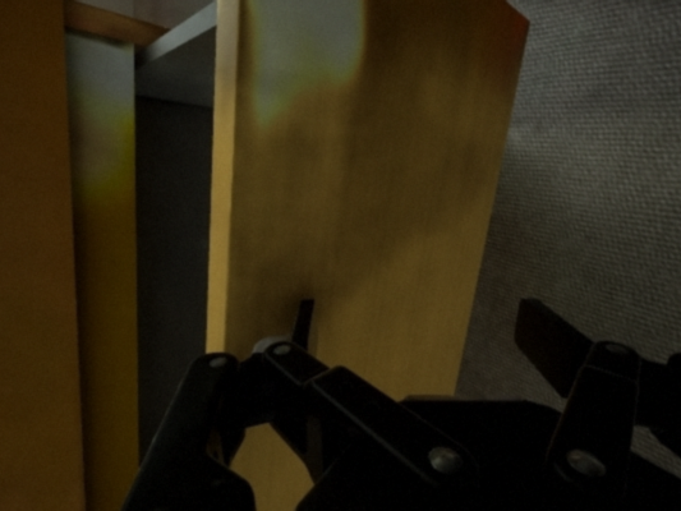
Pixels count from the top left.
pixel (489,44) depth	0.205 metres
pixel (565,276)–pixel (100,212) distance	0.526 metres
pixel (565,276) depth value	0.468 metres
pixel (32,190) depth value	0.231 metres
